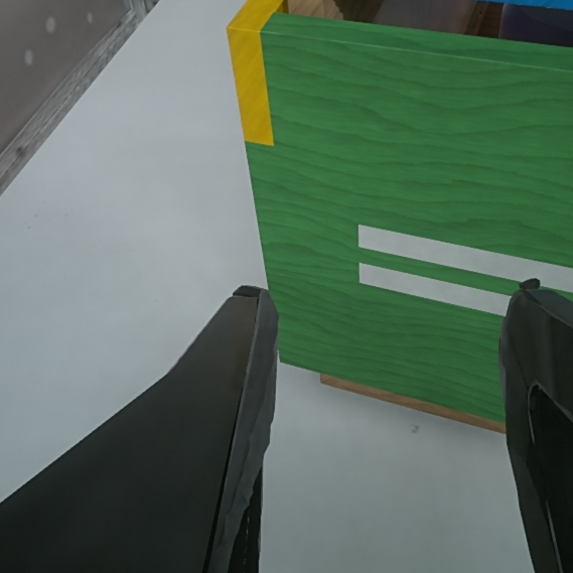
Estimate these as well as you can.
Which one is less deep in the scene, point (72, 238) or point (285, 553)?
point (285, 553)

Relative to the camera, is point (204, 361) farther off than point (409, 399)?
no

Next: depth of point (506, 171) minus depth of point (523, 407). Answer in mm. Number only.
58

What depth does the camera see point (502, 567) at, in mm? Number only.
219

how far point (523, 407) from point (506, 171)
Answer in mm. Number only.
72

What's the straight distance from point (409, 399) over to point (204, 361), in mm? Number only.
184

